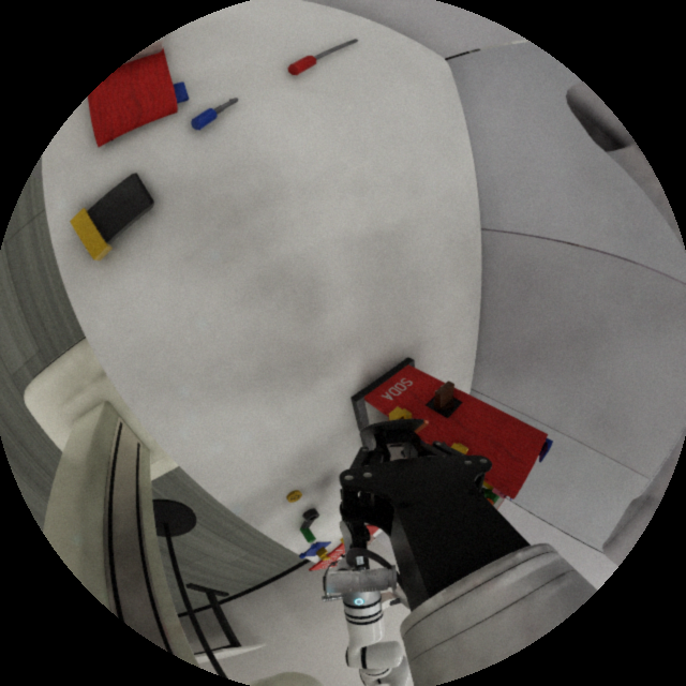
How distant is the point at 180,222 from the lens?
0.462 feet

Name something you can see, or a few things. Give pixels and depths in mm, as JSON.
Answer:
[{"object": "red-handled rod", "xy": [299, 70], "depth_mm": 121}, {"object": "brown angled block", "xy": [443, 400], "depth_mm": 251}]

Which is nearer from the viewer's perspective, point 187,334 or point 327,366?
point 187,334

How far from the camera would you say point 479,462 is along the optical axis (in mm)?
116

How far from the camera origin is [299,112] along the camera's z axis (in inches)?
6.05

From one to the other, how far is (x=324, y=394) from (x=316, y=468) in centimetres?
12.8

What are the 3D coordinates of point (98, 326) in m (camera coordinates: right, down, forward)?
(-0.189, -0.013, 0.121)

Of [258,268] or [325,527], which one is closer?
[258,268]

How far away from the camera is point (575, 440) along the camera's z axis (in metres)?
0.354

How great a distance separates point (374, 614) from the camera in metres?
0.191

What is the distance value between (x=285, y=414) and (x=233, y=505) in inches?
6.21

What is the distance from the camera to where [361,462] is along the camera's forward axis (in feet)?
0.450

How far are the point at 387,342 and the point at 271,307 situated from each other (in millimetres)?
167

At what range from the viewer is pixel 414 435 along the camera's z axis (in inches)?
6.84

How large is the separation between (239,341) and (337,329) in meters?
0.105

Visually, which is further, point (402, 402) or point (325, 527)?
point (325, 527)

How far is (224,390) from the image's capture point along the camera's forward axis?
207 millimetres

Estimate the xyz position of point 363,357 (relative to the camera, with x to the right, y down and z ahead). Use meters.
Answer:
(0.026, 0.018, 0.302)
